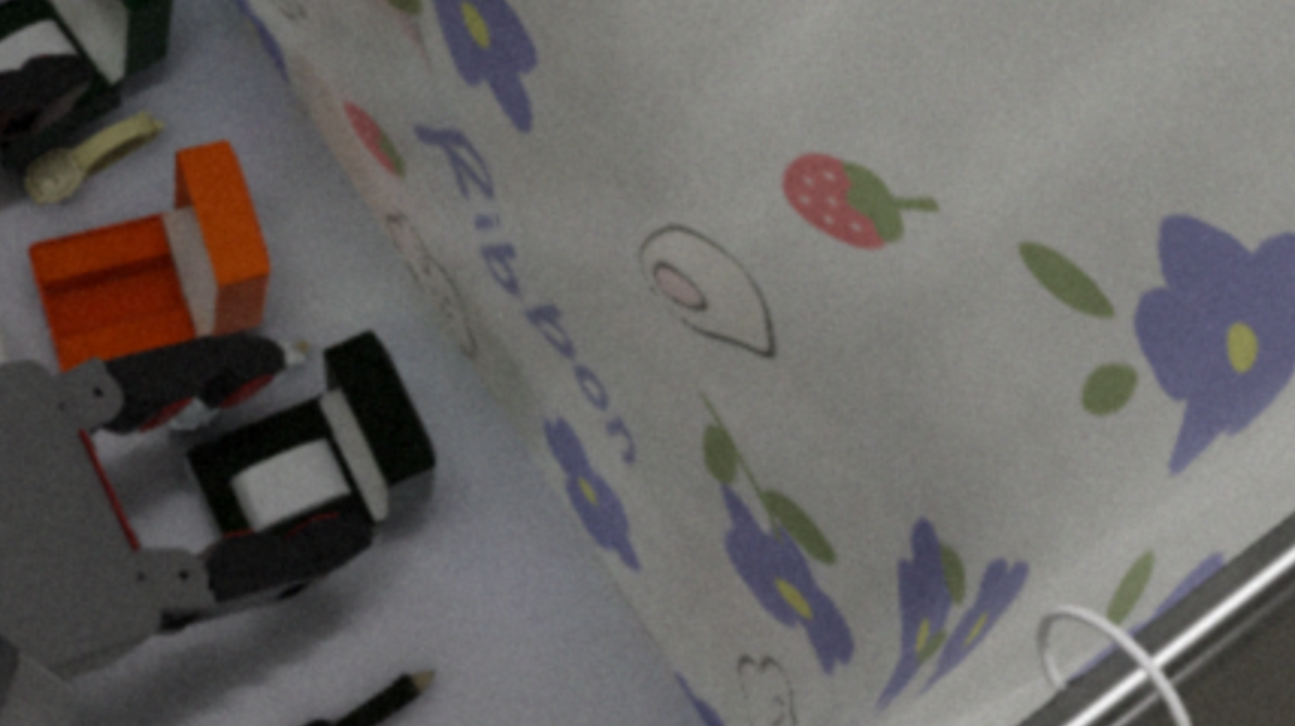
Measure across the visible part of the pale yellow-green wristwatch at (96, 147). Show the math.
Real size ≈ 10.4 cm
Endpoints: (30, 193), (148, 112)
Size in pixels = √((148 − 30)² + (193 − 112)²) = 143 px
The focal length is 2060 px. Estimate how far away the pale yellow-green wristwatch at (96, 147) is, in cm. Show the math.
Depth = focal length × real size ÷ size in pixels = 2060 × 10.4 ÷ 143 = 149.8 cm
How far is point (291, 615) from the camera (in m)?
1.42
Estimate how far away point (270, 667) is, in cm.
139.9
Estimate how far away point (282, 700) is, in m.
1.39
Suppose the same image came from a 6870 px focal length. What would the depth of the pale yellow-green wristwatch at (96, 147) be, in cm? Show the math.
Depth = focal length × real size ÷ size in pixels = 6870 × 10.4 ÷ 143 = 499.6 cm
